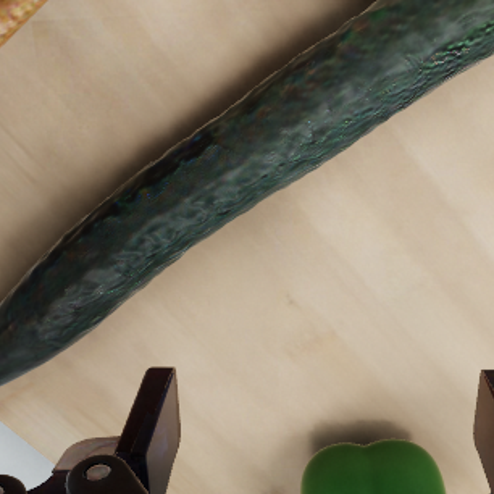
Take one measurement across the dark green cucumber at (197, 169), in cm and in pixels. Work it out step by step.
Real span: about 3.4 cm
Edge pixels: (179, 142), (232, 220)
Apparent span = sqrt((232 - 179)^2 + (220 - 142)^2) = 94 px
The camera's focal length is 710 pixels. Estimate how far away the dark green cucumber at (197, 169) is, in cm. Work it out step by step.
Depth = focal length * real span / apparent span = 710 * 3.4 / 94 = 25.7 cm
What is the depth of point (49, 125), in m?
0.27
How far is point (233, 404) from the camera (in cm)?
32.4
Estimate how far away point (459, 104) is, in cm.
27.6
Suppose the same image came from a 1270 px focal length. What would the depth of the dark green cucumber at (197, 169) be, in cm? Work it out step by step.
Depth = focal length * real span / apparent span = 1270 * 3.4 / 94 = 45.9 cm
